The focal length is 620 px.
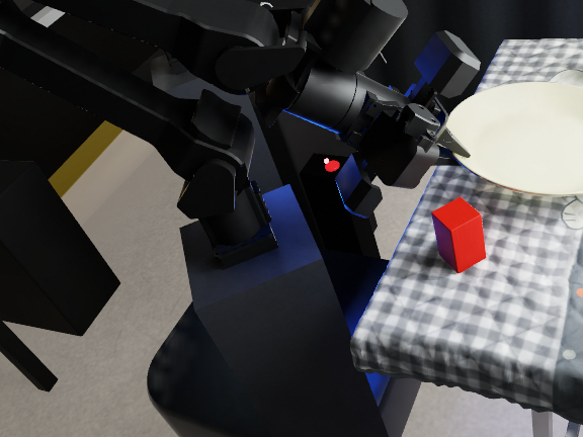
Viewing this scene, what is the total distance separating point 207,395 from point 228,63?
33.20 inches

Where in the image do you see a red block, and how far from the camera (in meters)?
(457,238), 0.539 meters

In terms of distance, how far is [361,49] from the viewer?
0.490 meters

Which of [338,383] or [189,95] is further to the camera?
[189,95]

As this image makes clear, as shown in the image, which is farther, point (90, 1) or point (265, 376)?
point (265, 376)

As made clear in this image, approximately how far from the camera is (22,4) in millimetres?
1547

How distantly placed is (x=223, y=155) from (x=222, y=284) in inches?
6.00

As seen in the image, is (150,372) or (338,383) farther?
(150,372)

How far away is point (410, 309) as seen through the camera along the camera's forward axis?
0.555 meters

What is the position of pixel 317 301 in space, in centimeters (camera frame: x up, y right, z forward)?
(-9.0, 2.8, 67.3)

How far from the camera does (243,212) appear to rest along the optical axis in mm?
634

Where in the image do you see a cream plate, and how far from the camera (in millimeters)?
(517, 122), 674 millimeters

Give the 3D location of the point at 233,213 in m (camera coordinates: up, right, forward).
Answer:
(0.005, -0.058, 0.627)

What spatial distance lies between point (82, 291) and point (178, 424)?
2.161 feet

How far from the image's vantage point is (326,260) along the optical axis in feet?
4.480

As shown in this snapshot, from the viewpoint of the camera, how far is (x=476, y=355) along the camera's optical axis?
50.4 centimetres

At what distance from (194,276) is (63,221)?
3.653 feet

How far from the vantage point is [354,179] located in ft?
1.989

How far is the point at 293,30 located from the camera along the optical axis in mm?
501
